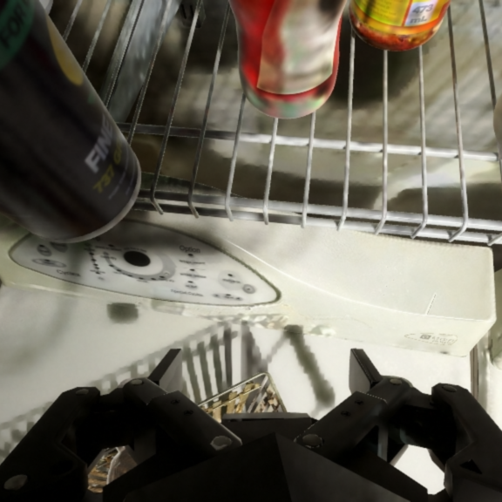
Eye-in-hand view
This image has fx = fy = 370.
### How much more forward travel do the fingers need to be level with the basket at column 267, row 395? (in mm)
Estimated 193 millimetres.

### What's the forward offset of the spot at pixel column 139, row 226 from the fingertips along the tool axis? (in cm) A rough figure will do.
Approximately 23 centimetres.

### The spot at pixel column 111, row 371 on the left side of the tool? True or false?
true

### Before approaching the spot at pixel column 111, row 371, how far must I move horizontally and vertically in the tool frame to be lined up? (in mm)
It's 212 millimetres to the left and 139 millimetres down.

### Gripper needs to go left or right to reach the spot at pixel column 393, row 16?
For the spot at pixel column 393, row 16, it's right.

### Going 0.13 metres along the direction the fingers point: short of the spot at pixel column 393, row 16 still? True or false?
false

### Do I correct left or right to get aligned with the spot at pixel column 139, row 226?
Left!

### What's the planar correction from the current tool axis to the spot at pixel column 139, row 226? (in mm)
To center the spot at pixel column 139, row 226 on the tool axis, the gripper moves 146 millimetres to the left and 62 millimetres up.

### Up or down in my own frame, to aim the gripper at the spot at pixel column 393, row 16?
To aim directly at the spot at pixel column 393, row 16, the end effector must shift, in its own frame, up.

